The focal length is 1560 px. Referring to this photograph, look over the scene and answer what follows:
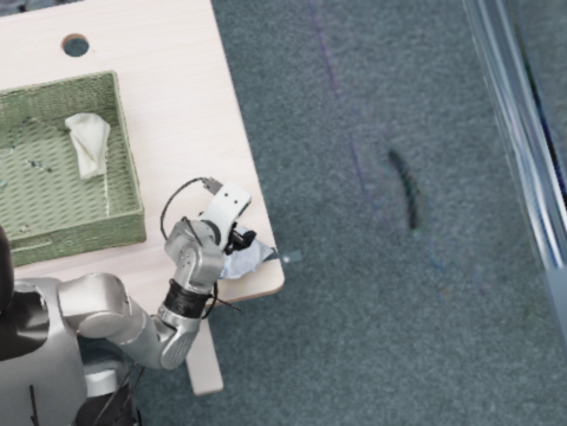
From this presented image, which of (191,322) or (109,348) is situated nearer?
(191,322)

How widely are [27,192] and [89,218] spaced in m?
0.114

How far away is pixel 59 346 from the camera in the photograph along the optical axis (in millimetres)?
2149

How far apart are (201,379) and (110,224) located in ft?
2.635

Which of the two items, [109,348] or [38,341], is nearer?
[38,341]

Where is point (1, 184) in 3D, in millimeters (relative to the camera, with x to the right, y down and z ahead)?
(-471, -48, 2603)

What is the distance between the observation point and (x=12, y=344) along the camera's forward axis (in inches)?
83.21

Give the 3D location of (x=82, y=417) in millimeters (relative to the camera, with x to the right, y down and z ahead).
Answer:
(-324, 328, 2507)

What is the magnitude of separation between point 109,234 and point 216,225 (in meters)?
0.208

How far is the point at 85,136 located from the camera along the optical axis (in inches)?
102.66

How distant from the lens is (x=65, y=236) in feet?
8.152

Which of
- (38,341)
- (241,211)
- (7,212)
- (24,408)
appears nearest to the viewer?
(38,341)

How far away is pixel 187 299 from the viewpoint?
2.316 metres

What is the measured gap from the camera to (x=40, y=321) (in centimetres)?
213.6

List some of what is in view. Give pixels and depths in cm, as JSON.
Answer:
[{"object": "pale sock", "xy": [90, 162], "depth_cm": 259.8}]

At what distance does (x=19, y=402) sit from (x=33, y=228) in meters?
0.417

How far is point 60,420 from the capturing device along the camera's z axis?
2.343 meters

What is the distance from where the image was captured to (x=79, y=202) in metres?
2.596
